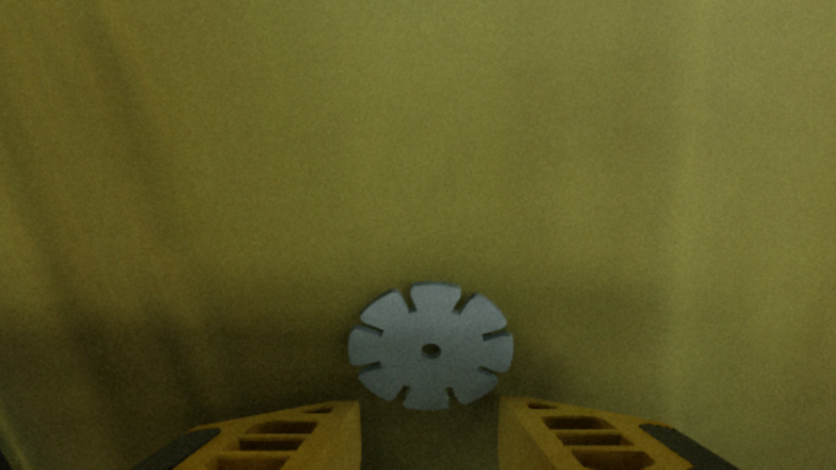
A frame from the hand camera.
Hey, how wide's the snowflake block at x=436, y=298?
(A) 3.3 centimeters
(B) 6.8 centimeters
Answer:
(A)
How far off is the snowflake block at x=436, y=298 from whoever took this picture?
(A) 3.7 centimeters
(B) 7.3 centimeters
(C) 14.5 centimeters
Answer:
(C)
